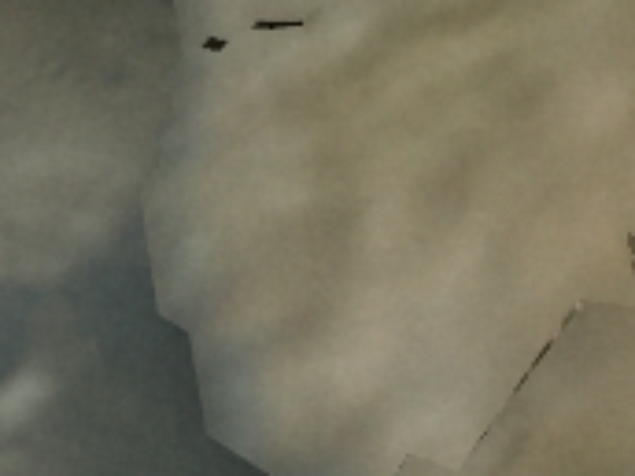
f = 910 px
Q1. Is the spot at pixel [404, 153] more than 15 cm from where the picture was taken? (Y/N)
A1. N.

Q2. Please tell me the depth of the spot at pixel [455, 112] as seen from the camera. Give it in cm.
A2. 8.8

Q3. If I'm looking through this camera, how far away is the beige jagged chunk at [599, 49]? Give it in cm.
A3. 8.2

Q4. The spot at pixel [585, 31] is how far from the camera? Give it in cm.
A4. 8.4

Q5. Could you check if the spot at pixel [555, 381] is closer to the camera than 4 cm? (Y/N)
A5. N.

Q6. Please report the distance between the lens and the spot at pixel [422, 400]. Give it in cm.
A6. 8.1

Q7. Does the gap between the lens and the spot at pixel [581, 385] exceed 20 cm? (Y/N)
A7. N.

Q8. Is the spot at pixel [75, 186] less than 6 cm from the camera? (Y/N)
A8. N.

